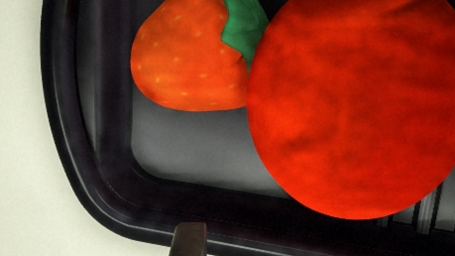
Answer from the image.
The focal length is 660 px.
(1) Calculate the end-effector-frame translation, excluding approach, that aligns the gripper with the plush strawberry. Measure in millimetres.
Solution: left 54, then up 34
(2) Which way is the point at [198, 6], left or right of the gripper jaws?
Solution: left
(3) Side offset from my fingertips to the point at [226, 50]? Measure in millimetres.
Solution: left 36
